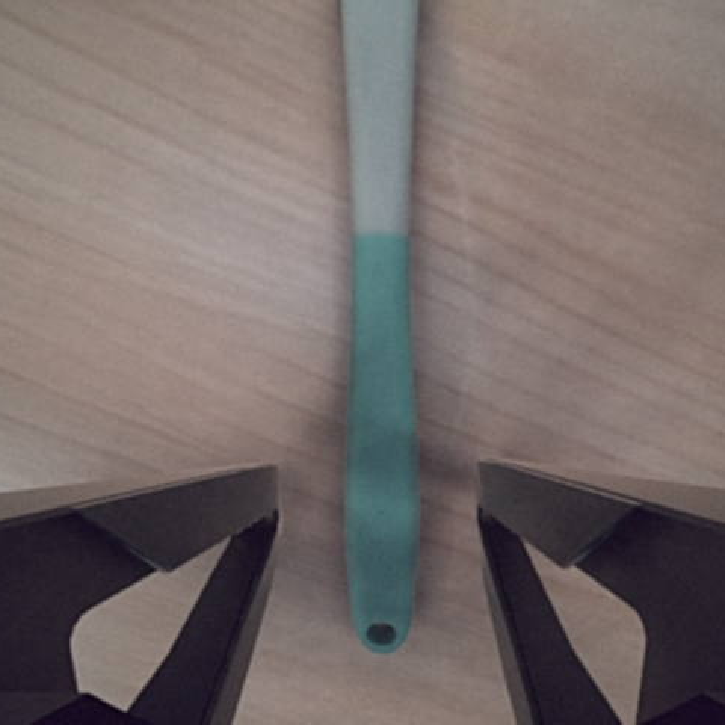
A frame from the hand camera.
[INFO] forward gap from the gripper tips along the gripper's pointing direction to the point at (144, 447) (mm): 7
[INFO] the point at (144, 447) left-right relation to gripper: left
